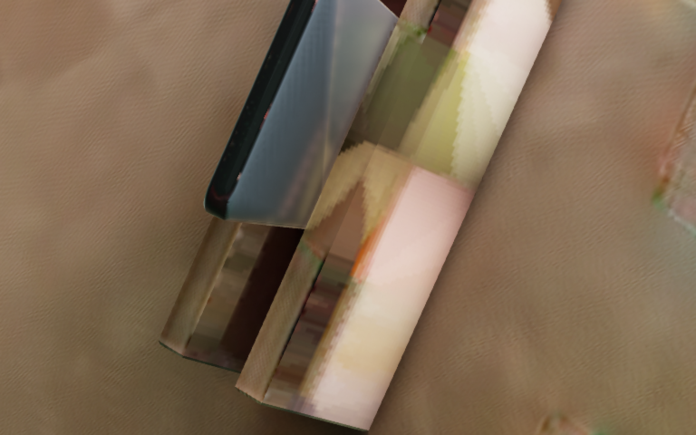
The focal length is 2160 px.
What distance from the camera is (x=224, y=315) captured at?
749 millimetres

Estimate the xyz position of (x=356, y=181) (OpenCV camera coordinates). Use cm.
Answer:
(0.3, -1.2, 71.3)

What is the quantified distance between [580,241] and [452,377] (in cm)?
6.6

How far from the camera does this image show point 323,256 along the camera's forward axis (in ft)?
2.341

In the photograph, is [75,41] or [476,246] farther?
[75,41]

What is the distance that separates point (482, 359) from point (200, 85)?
184mm

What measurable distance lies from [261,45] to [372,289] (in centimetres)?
14.3

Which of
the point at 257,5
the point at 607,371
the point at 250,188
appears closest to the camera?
the point at 250,188

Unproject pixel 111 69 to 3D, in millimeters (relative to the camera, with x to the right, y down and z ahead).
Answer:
(-97, -61, 885)

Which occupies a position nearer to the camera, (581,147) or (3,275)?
(581,147)

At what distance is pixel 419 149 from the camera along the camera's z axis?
727mm

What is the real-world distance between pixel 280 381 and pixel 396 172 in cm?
8.0

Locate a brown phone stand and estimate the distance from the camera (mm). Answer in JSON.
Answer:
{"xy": [334, 297], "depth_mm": 723}

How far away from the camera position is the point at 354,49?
2.201 ft

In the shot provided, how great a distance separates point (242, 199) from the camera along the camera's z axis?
60.5cm

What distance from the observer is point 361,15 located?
2.154 feet

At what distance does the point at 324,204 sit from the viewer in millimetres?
719

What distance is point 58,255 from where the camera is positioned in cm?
87.9
